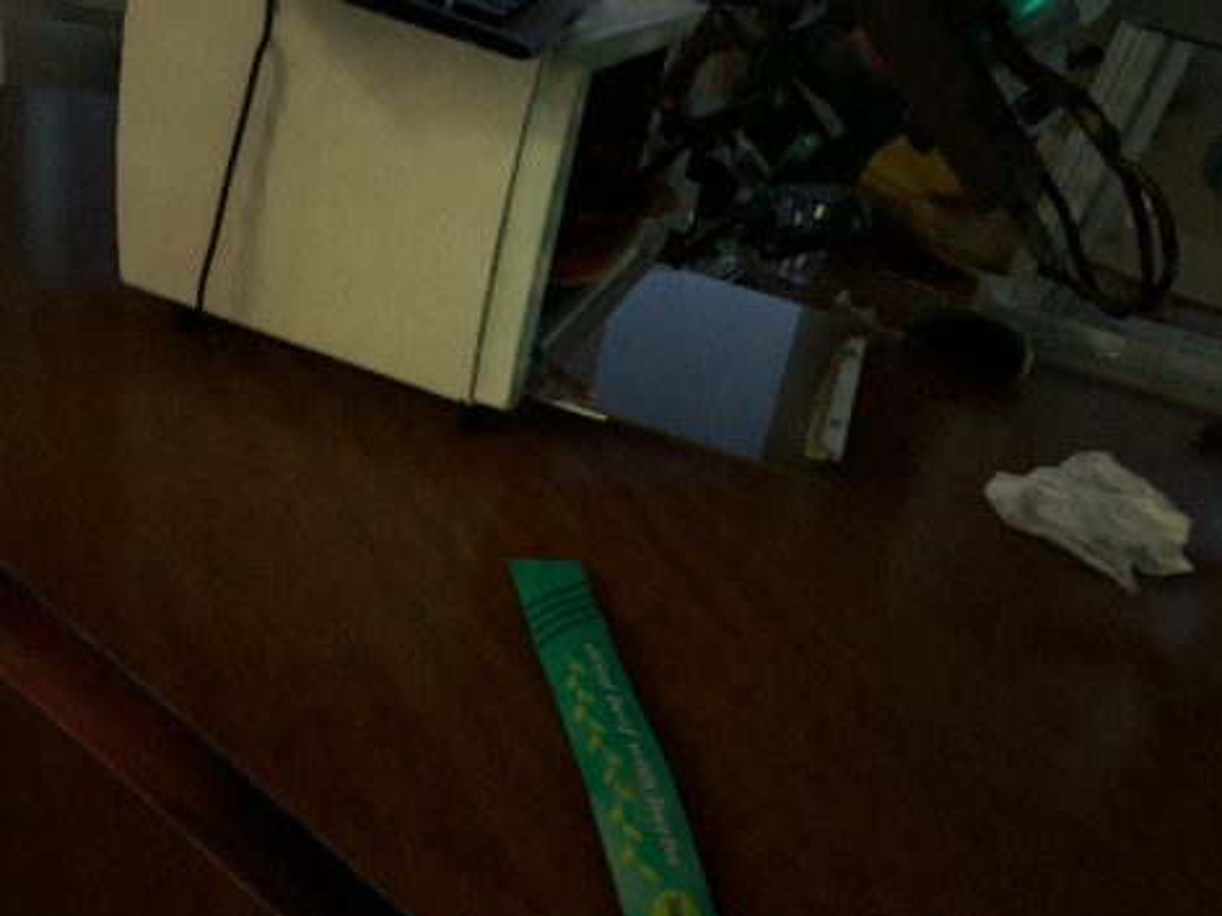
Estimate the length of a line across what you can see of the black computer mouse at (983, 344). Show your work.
Actual span ≈ 10.1 cm
Opposite edges: (911, 312), (1029, 365)
Span in the image = √((1029 - 911)² + (365 - 312)²) = 129 px
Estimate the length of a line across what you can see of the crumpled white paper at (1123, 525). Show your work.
Actual span ≈ 10.8 cm
Opposite edges: (1030, 473), (1190, 563)
Span in the image = √((1190 - 1030)² + (563 - 473)²) = 184 px
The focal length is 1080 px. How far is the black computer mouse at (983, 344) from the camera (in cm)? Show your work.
Distance from the camera = focal length × actual span / span in the image = 1080 × 10.1 / 129 = 84.6 cm
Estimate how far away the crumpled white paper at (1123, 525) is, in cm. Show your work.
Distance from the camera = focal length × actual span / span in the image = 1080 × 10.8 / 184 = 63.4 cm
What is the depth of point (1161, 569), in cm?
62.8
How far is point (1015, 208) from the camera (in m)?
0.461
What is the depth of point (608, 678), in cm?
41.9
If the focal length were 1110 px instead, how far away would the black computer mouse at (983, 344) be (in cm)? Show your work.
Distance from the camera = focal length × actual span / span in the image = 1110 × 10.1 / 129 = 86.9 cm
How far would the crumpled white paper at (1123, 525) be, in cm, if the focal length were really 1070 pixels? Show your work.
Distance from the camera = focal length × actual span / span in the image = 1070 × 10.8 / 184 = 62.8 cm
